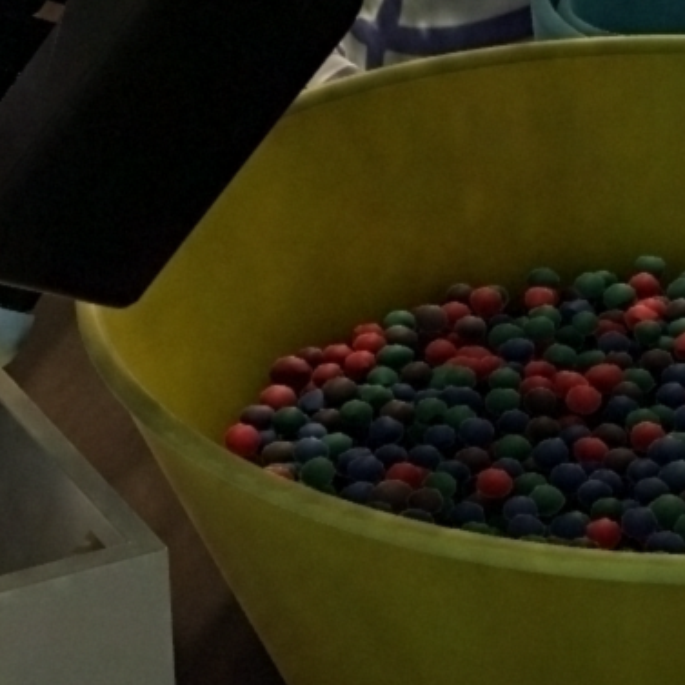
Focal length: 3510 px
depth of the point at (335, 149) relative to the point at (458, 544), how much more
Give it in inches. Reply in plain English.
That's about 5.2 inches.

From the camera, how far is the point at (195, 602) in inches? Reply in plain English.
Depth: 21.7 inches.

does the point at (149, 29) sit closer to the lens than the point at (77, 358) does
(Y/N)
Y

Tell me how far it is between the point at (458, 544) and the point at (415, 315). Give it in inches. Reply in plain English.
roughly 5.2 inches

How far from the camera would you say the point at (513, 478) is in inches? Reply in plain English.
20.4 inches from the camera.

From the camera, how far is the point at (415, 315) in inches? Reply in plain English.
That's 22.0 inches.

